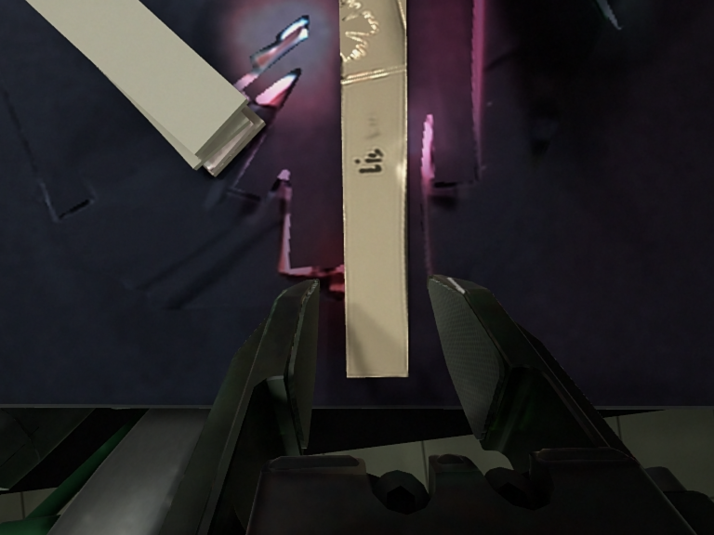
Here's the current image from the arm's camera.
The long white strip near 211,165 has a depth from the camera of 0.12 m.
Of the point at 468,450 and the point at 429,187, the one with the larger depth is the point at 468,450.
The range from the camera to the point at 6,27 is 0.13 m.
